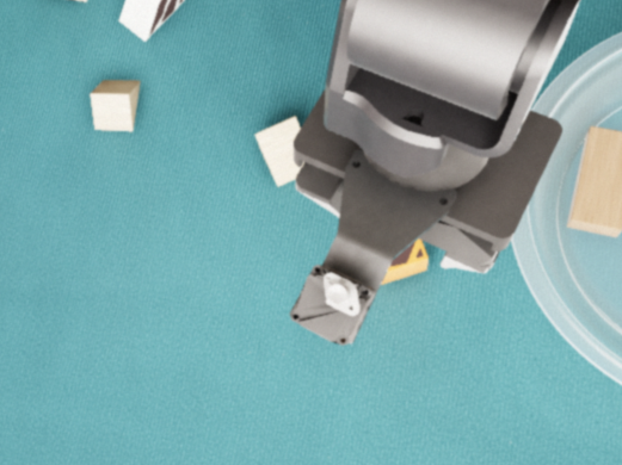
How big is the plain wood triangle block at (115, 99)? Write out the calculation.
True size ≈ 3.7 cm
Edges: (115, 79), (115, 131)
Apparent size = 131 - 79 = 52 px
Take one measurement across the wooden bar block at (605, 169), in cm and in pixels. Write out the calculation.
True size ≈ 6.1 cm
Edges: (593, 232), (614, 130)
Apparent size = √((614 - 593)² + (232 - 130)²) = 104 px
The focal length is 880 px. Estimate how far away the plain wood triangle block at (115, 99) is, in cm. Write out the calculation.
Distance = focal length · true size / apparent size = 880 · 3.7 / 52 = 62.6 cm
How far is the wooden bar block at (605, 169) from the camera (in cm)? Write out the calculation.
Distance = focal length · true size / apparent size = 880 · 6.1 / 104 = 51.6 cm
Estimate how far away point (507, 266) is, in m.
0.516
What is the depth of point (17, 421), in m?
0.551
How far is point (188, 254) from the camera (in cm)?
56.0
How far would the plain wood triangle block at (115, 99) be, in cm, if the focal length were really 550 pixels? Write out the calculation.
Distance = focal length · true size / apparent size = 550 · 3.7 / 52 = 39.1 cm
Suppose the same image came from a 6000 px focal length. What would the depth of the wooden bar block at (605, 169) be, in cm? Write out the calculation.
Distance = focal length · true size / apparent size = 6000 · 6.1 / 104 = 351.9 cm
